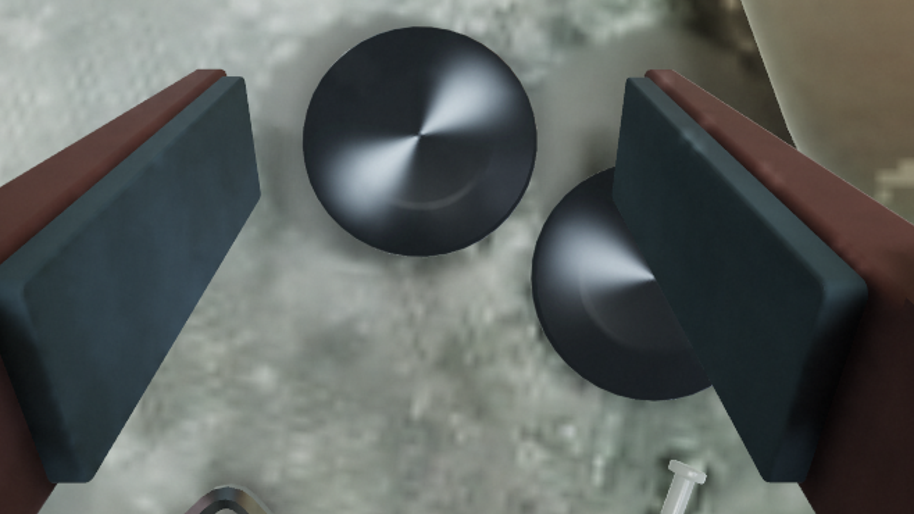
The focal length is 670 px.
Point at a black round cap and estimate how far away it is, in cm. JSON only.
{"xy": [402, 96], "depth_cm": 13.2}
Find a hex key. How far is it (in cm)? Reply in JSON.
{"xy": [250, 511], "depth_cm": 12.5}
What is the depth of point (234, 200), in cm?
9.4
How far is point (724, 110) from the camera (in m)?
0.081
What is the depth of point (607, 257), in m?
0.130
